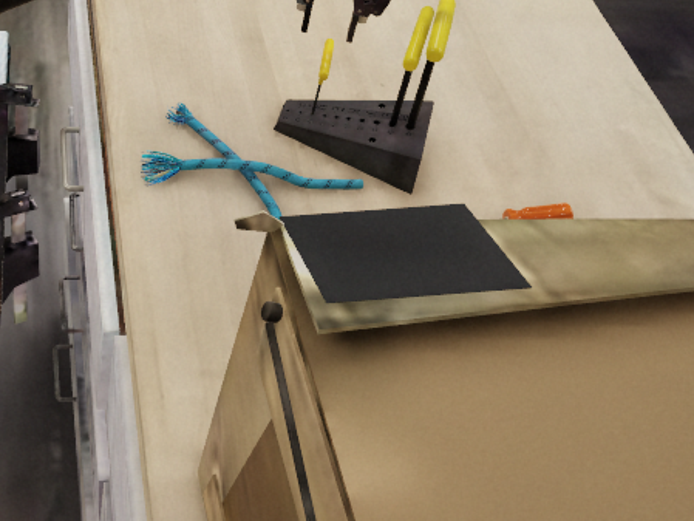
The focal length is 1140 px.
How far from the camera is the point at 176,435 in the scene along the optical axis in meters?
1.11

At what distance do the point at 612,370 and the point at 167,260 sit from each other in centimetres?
58.8

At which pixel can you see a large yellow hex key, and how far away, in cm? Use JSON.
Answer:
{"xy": [447, 0], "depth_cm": 138.5}

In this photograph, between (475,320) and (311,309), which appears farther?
(475,320)

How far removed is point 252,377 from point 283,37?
0.83 meters

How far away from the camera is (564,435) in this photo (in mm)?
795

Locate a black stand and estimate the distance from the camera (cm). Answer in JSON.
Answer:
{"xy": [347, 121], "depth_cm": 147.2}

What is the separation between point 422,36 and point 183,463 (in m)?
0.58

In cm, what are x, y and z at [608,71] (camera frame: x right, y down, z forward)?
(39.6, -28.7, 174.2)

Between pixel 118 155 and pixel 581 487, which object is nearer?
pixel 581 487

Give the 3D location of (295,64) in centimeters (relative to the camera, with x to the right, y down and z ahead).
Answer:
(-7.2, -27.6, 159.0)

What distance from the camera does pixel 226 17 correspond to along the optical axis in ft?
5.37

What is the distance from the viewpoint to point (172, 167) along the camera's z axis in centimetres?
136.0

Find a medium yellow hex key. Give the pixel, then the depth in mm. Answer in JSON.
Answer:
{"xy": [410, 61], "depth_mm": 1324}

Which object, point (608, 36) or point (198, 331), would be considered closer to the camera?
point (198, 331)

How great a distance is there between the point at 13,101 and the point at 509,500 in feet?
3.53

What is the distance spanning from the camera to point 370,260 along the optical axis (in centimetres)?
84.6

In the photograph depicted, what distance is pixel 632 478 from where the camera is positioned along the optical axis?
784 mm

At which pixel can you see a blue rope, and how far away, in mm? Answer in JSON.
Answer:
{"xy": [164, 166], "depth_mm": 1358}

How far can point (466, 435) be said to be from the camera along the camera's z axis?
2.543 ft

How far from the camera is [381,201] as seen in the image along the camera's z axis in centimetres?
142.1
